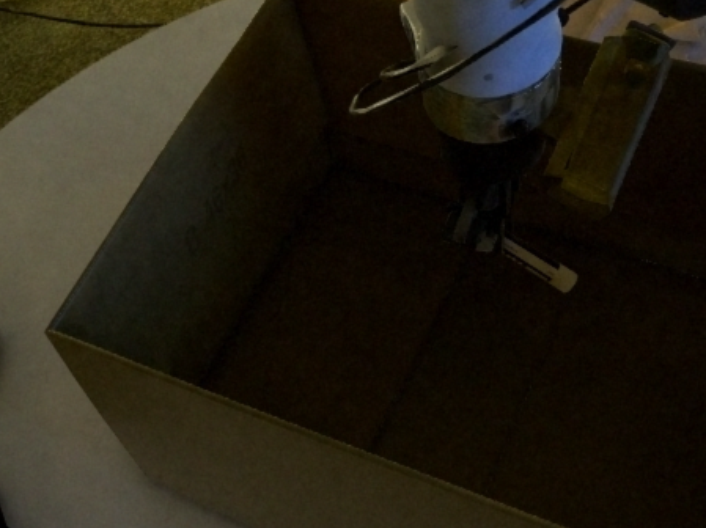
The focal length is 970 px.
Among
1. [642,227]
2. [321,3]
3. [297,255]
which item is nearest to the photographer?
[321,3]

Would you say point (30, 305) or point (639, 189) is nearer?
point (639, 189)

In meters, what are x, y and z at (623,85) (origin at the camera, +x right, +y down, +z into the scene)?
(0.173, -0.114, 0.634)

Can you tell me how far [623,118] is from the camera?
62.4cm

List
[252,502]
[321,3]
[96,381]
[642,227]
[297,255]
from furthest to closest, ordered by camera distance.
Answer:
[297,255]
[642,227]
[321,3]
[252,502]
[96,381]

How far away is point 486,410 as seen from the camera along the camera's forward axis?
0.851m

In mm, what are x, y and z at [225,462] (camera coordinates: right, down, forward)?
(-93, 146, 702)

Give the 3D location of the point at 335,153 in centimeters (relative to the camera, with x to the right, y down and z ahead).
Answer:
(-1.8, -11.3, 99.5)

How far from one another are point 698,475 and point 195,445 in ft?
1.344

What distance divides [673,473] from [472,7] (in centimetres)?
45.6

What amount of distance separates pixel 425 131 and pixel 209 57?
1.198 ft

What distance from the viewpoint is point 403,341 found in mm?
892

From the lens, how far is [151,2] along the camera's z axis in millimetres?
2267

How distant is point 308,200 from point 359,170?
0.061m

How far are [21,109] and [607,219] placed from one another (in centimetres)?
162.3

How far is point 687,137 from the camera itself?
0.745 m

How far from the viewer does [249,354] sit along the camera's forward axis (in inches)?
35.53

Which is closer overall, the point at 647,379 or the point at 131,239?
the point at 131,239

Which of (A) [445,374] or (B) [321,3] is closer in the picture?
(B) [321,3]

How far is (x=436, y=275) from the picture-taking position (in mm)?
926

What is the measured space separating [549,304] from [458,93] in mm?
358

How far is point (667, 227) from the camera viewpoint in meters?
0.855

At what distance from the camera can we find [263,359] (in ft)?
2.947
